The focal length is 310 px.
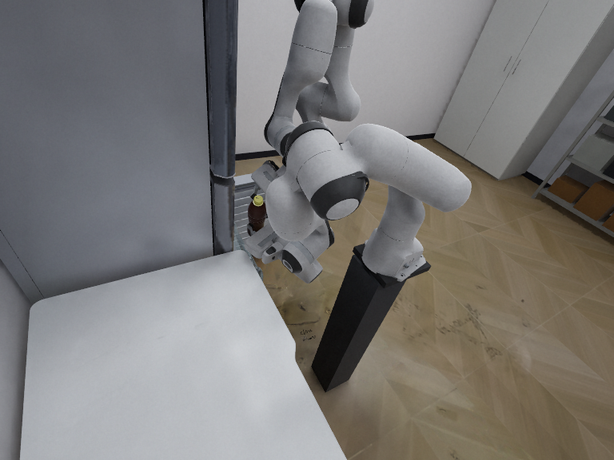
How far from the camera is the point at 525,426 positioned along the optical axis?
1.540 meters

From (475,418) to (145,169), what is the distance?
5.875 ft

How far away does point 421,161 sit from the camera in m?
0.685

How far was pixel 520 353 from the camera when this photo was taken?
1.858m

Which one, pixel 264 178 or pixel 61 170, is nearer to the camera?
pixel 61 170

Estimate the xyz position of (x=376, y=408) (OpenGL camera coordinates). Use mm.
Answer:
(328, -848, -1488)

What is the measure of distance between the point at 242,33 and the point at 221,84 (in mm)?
1940

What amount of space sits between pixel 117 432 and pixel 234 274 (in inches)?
19.13

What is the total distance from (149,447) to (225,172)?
0.657 m

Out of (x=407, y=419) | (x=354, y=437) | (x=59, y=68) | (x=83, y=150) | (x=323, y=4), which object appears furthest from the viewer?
(x=407, y=419)

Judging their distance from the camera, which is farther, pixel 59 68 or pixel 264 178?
pixel 264 178

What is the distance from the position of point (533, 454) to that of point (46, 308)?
6.641ft

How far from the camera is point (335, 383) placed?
1.484 m

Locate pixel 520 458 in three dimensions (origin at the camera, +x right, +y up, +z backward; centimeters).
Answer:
(97.1, -104.3, -142.8)

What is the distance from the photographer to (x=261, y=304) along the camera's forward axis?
949mm

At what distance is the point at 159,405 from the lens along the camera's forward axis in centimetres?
70.6

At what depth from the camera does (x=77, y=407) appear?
677 millimetres

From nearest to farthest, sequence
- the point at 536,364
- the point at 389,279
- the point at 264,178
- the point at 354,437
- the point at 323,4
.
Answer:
the point at 323,4 → the point at 389,279 → the point at 264,178 → the point at 354,437 → the point at 536,364

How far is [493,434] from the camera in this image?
58.54 inches

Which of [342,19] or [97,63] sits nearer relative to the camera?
[97,63]

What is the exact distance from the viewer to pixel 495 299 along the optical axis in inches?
84.98

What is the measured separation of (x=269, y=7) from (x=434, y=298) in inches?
92.65

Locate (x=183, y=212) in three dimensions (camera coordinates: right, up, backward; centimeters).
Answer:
(-36.2, 5.0, -92.0)
